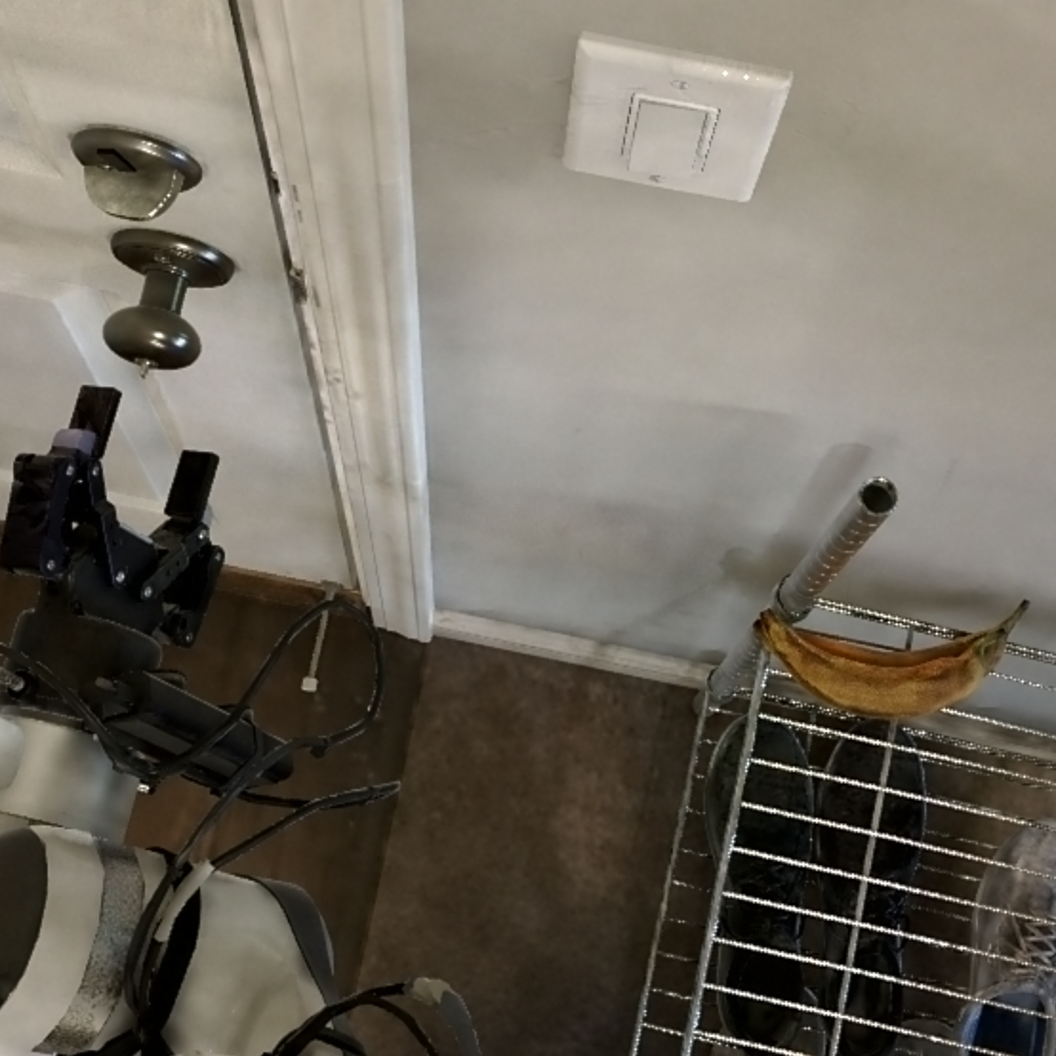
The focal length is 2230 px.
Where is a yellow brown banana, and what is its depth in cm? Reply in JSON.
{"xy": [875, 702], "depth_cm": 144.4}
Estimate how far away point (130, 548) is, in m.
1.135
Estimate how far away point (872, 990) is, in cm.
184.1
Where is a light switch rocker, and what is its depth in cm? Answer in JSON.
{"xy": [654, 142], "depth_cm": 88.3}
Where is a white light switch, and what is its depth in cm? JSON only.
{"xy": [687, 81], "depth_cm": 82.8}
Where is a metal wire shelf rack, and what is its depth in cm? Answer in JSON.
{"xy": [732, 671], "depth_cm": 180.6}
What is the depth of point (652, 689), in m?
2.079
